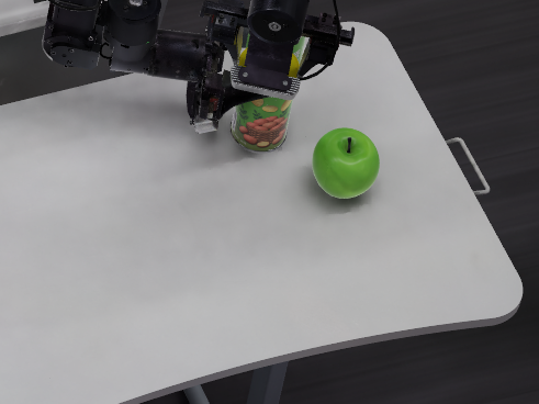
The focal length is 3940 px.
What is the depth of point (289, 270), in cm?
458.8
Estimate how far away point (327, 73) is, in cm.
478.4
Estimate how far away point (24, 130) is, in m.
4.69
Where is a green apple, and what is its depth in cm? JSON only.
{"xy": [354, 158], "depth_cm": 461.3}
